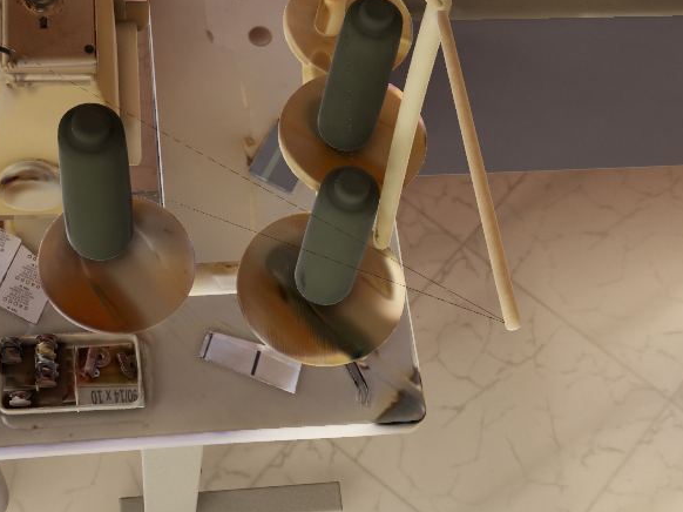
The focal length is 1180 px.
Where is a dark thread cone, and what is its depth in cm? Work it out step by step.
Location: (362, 22)
Opposite edges: (330, 65), (389, 81)
Apparent size = sqrt((389 - 330)**2 + (81 - 65)**2) = 61 px
Actual size ~ 4.8 cm
Distance from the camera = focal length * actual size / apparent size = 1180 * 4.8 / 61 = 92.9 cm
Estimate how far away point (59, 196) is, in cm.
111.3
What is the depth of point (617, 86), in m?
1.54
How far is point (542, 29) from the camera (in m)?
1.41
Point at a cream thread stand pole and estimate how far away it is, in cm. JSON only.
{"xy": [386, 223], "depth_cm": 95.9}
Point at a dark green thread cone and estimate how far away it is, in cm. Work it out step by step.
Location: (92, 135)
Opposite edges: (61, 185), (130, 178)
Apparent size = sqrt((130 - 61)**2 + (185 - 178)**2) = 69 px
Actual size ~ 5.1 cm
Distance from the camera = focal length * actual size / apparent size = 1180 * 5.1 / 69 = 87.2 cm
